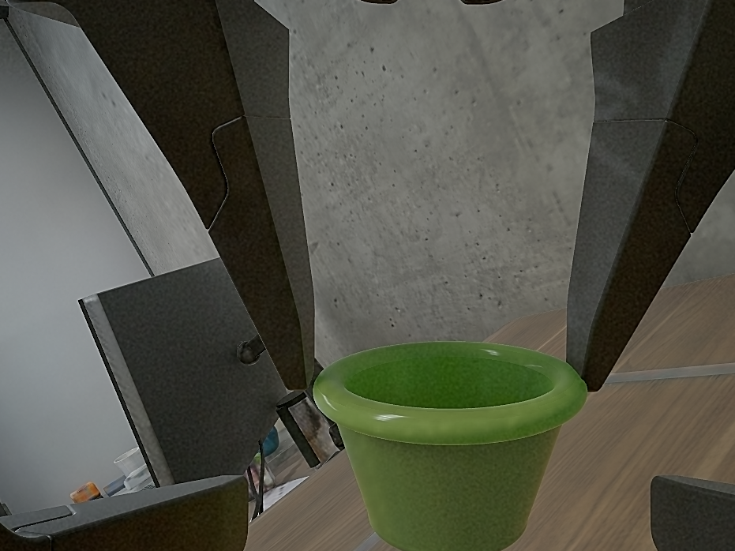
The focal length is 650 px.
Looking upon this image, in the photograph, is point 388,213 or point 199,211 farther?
point 388,213

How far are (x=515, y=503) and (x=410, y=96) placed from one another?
94.7 cm

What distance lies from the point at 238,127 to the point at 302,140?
123.0 centimetres

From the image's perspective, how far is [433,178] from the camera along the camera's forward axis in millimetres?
1045

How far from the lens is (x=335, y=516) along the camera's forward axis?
2.161ft

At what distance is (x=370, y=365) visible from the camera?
0.452 feet

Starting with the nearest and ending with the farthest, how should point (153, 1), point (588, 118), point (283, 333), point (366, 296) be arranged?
point (153, 1) < point (283, 333) < point (588, 118) < point (366, 296)

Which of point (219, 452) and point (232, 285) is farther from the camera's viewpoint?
point (232, 285)

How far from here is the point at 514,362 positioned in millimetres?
137

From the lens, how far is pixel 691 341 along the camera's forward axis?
1.980 feet

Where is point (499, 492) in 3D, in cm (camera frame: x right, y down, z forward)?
(2.2, 3.7, 10.8)

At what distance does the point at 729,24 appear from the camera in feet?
0.270

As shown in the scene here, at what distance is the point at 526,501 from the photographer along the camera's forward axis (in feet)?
0.376

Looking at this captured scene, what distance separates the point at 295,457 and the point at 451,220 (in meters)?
0.801

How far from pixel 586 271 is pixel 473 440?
40mm

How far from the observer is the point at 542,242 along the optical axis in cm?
92.5

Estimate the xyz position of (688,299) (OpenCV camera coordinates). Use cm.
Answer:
(36.4, 2.7, 70.9)
